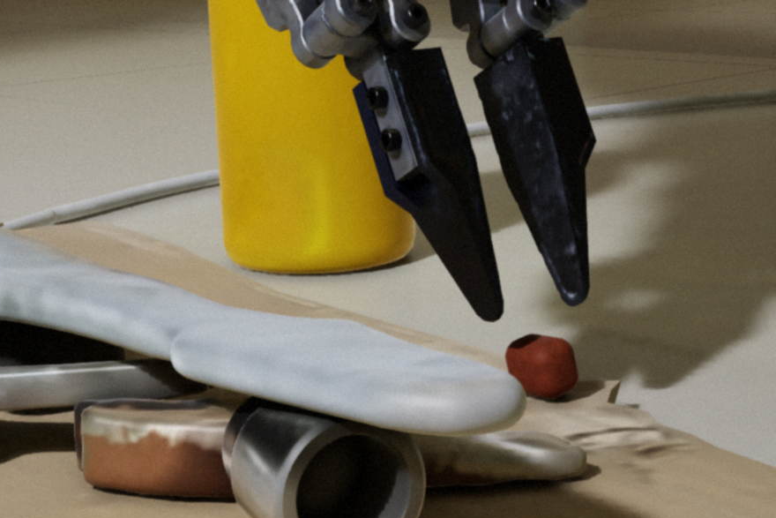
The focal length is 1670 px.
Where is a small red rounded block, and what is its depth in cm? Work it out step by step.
Pixel: (539, 364)
Endpoints: (534, 334), (549, 398)
Apparent span = sqrt((549 - 534)**2 + (398 - 334)**2) = 66 px
Actual span ~ 1.5 cm
Depth = focal length * actual span / apparent span = 1670 * 1.5 / 66 = 38.0 cm
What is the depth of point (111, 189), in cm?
71.7
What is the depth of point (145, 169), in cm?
76.6
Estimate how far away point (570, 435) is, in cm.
34.7
